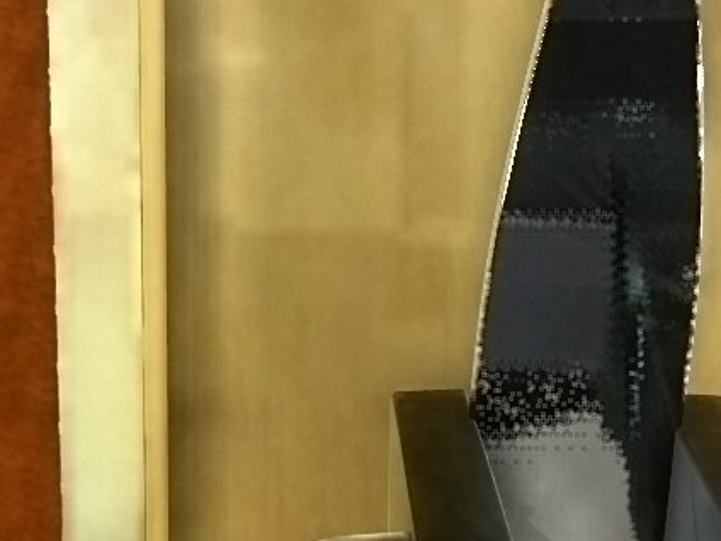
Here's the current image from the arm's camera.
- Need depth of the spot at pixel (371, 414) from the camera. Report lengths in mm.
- It's roughly 199 mm from the lens.
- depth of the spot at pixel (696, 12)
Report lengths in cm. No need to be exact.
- Its depth is about 15 cm.
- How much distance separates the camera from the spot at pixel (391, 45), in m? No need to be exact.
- Approximately 0.18 m.
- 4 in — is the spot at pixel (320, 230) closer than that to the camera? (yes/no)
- no
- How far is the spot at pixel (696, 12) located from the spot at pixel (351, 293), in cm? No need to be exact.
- roughly 6 cm
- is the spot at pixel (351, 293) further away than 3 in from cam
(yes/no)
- yes
